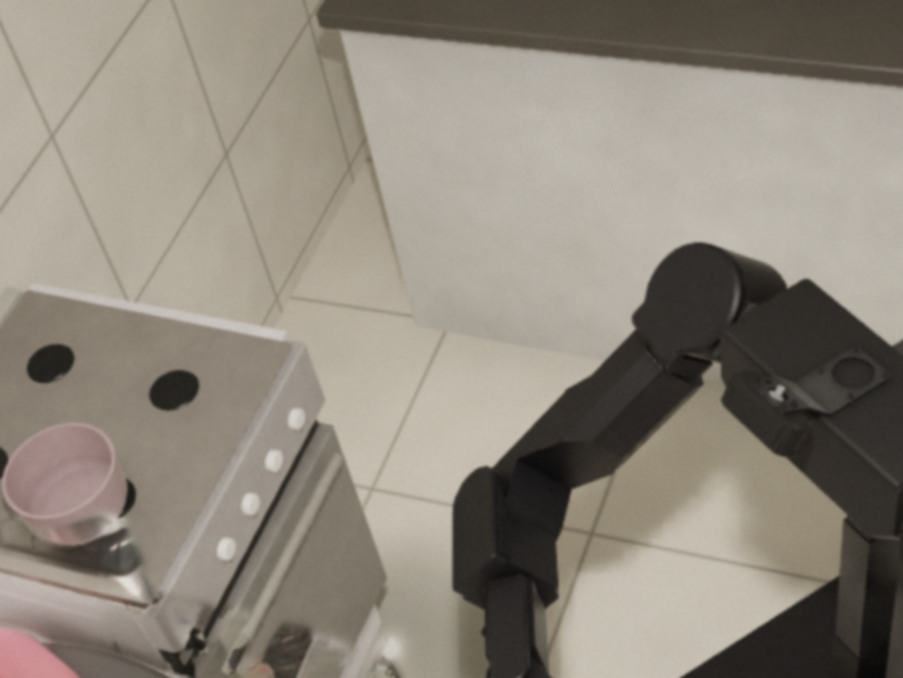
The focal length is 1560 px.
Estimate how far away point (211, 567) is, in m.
2.180
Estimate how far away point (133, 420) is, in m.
2.251
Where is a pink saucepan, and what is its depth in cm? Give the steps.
Pixel: (53, 473)
Edge pixels: (30, 437), (107, 529)
Apparent size = √((107 - 30)² + (529 - 437)²) = 120 px
Physical size ≈ 17.1 cm
Distance = focal length · physical size / apparent size = 1560 · 17.1 / 120 = 222.3 cm
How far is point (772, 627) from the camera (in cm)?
250.9
